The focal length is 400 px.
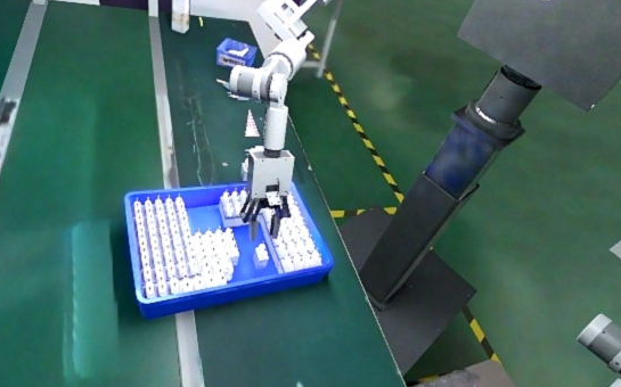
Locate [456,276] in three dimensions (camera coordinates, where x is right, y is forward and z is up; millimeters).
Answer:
(611, 1707, -347)

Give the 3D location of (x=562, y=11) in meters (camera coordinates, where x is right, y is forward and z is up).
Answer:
(0.482, 0.780, 0.349)

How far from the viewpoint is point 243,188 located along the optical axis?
1103 millimetres

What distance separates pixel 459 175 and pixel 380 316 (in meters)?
0.65

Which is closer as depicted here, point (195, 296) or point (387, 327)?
point (195, 296)

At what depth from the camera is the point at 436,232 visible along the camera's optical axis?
1211 millimetres

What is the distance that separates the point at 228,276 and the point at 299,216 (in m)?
0.25

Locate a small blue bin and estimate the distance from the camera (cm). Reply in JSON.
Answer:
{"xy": [225, 59], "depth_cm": 162.9}

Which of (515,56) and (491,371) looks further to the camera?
(491,371)

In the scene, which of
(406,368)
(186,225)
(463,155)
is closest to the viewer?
(186,225)

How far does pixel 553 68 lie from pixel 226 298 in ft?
2.79

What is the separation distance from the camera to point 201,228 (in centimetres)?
103.9

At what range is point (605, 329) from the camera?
2.090 feet

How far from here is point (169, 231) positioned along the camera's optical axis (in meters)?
0.96

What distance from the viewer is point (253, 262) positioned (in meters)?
1.01

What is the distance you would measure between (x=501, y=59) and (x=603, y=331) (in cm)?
56.6

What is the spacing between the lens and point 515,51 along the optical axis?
0.86 m

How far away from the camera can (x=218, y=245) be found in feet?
3.17

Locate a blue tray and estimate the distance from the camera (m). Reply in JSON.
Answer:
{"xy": [202, 302], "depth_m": 0.885}

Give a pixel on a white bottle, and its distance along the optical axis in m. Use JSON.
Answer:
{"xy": [178, 9], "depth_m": 1.685}
